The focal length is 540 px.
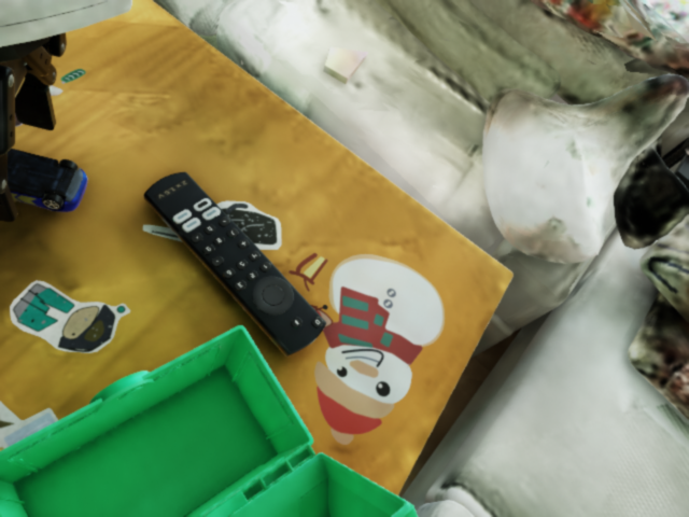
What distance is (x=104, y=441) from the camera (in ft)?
0.995

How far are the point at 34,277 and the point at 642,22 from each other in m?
1.231

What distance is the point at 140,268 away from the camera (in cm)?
35.9

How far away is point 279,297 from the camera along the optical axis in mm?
362

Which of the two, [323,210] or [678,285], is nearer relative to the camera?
[323,210]

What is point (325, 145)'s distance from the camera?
45.7 cm

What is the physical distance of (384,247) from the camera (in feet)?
1.410

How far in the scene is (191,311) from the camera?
35.7 cm

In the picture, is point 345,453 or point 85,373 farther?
point 345,453

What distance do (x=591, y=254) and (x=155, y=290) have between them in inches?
35.68

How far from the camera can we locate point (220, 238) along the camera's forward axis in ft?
1.209

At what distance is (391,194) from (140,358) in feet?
0.780

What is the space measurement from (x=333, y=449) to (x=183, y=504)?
0.313ft

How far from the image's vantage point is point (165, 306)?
353 mm

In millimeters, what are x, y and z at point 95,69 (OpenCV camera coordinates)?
(-194, -147, 418)

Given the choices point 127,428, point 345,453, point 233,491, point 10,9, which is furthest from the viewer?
point 345,453

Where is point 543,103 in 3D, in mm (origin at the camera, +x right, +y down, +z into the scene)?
(440, -342, 1188)
